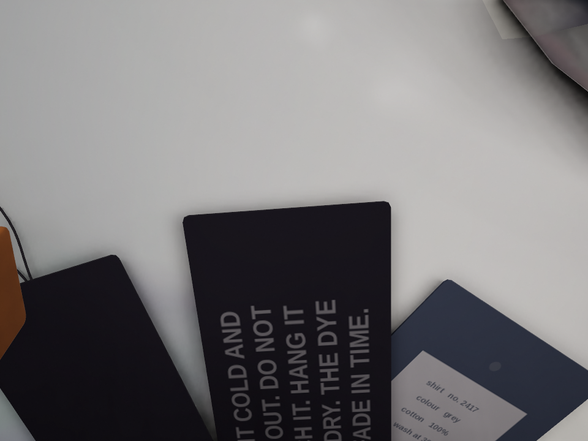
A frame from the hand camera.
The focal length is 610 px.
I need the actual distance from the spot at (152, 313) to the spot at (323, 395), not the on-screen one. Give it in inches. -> 2.0 in
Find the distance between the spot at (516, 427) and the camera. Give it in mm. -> 175 mm
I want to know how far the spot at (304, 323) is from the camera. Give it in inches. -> 6.0 in
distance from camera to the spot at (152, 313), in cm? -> 15.5 cm
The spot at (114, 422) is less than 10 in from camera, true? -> yes
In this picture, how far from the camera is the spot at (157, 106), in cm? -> 13.1 cm
